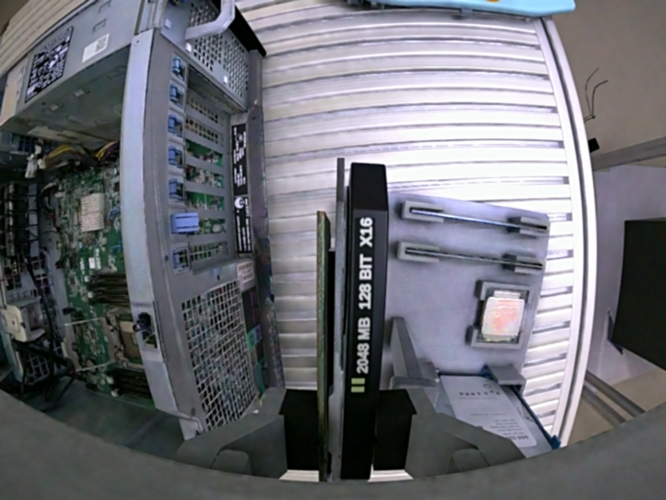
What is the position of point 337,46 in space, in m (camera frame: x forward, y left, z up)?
(0.294, -0.005, 0.223)

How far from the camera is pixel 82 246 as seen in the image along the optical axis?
31.0cm

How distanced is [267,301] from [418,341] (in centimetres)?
15.3

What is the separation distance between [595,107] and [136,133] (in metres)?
1.401

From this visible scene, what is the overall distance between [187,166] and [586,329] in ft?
1.554

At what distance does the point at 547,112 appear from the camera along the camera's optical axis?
0.272 meters

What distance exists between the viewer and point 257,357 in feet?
0.919

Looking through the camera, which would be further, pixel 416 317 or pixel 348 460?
pixel 416 317

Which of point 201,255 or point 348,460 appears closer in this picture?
point 348,460

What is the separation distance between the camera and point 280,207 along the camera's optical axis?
304 mm

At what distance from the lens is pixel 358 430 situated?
69mm

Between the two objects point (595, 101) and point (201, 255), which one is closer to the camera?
point (201, 255)

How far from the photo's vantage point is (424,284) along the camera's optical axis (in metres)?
0.288

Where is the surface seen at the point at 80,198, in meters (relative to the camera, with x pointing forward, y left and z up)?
(0.313, 0.330, 0.068)

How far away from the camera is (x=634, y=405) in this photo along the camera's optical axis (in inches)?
12.57

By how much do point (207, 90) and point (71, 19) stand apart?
0.147 m

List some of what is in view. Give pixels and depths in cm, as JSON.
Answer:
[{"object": "ram stick", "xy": [487, 258], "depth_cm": 25.5}, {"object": "cpu chip", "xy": [505, 319], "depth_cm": 26.7}, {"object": "gpu", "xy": [352, 383], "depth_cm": 6.8}]

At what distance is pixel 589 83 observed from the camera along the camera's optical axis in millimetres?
813
